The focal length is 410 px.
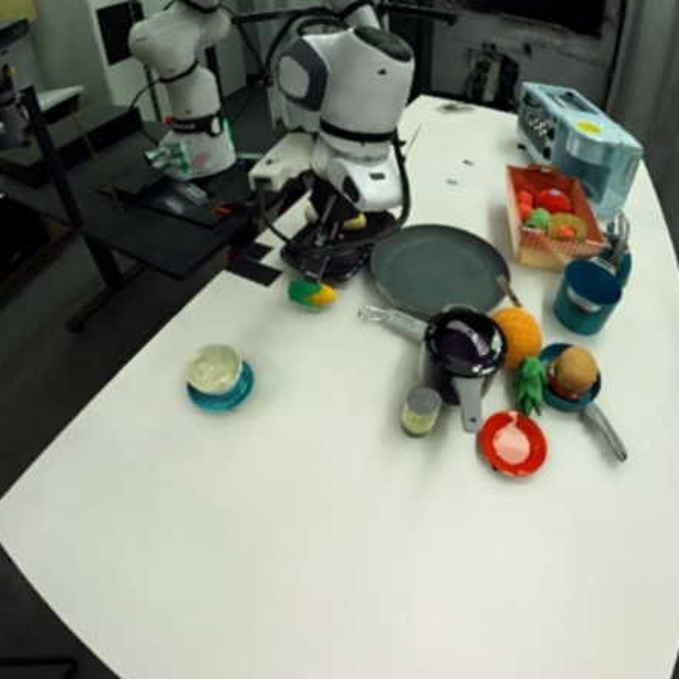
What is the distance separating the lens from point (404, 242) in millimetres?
776

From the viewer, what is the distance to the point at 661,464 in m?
0.473

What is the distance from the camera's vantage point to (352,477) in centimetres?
49.6

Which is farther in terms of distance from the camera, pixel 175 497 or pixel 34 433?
pixel 34 433

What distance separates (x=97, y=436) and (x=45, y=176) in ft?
3.238

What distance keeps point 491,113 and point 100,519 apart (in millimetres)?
1643

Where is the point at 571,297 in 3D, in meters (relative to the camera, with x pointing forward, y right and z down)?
(0.578, 0.364, -0.056)

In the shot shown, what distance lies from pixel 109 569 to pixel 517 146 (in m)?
1.402

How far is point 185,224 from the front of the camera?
2.693ft

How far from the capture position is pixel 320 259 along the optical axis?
0.516 meters

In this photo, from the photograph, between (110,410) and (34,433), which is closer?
(110,410)

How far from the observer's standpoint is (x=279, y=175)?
17.16 inches

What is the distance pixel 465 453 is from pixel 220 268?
1663mm

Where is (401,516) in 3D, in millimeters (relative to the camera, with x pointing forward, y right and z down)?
(463, 77, 211)

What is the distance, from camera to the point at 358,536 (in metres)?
0.448

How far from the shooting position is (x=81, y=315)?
5.279 feet

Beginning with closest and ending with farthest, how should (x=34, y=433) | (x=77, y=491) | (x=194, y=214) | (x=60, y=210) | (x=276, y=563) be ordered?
(x=276, y=563) < (x=77, y=491) < (x=194, y=214) < (x=60, y=210) < (x=34, y=433)
